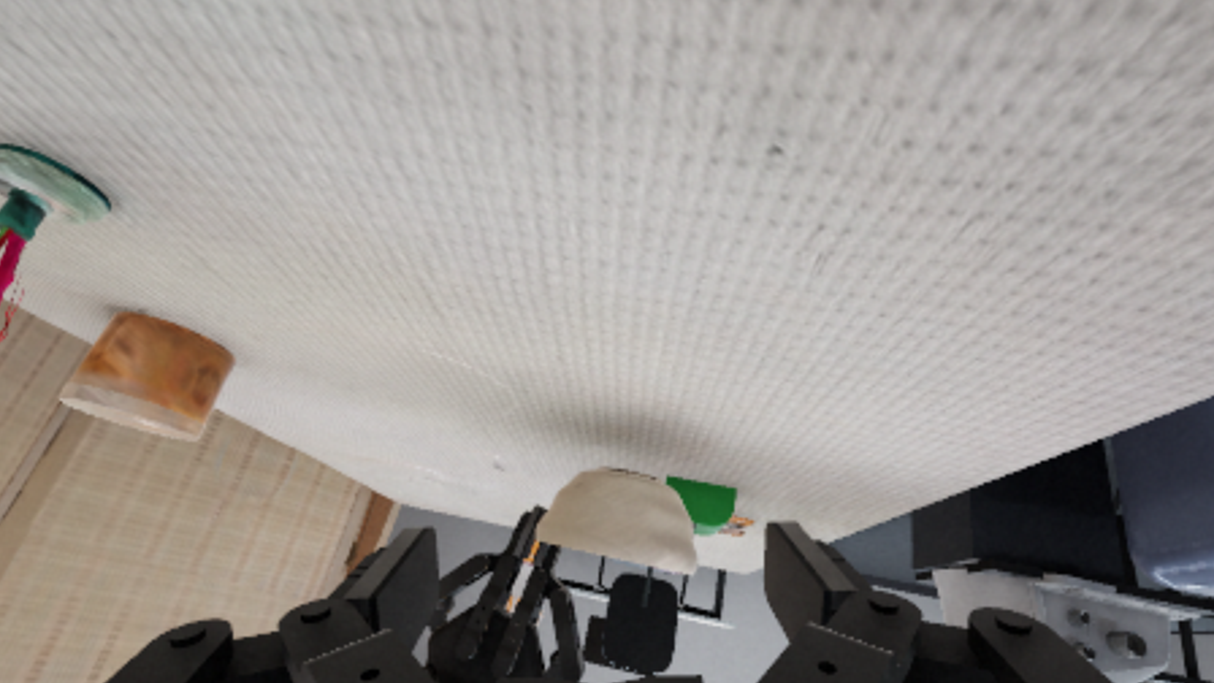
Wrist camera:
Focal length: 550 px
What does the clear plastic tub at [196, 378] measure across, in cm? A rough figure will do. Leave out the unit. 6
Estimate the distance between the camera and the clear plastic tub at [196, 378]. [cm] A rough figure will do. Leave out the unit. 39
